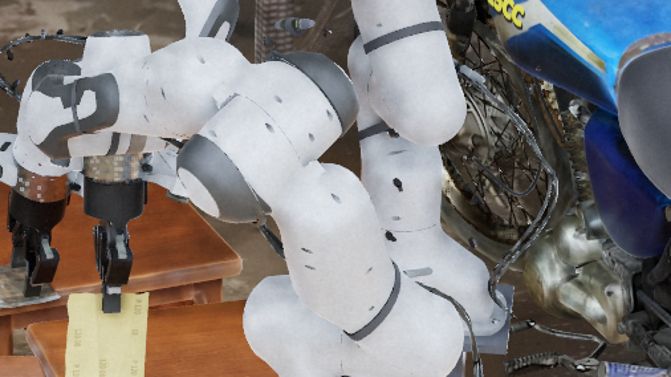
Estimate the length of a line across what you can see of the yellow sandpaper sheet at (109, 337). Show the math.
Physical size ~ 9.8 cm
Opposite edges: (67, 337), (145, 337)
Size in pixels = 145 - 67 = 78 px
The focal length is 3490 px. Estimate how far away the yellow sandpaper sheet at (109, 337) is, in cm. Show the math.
Depth = focal length * physical size / size in pixels = 3490 * 9.8 / 78 = 438.5 cm
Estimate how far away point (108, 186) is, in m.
4.244
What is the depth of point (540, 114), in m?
5.596
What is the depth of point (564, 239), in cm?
518.4
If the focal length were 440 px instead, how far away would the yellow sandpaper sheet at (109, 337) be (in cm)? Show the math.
Depth = focal length * physical size / size in pixels = 440 * 9.8 / 78 = 55.3 cm
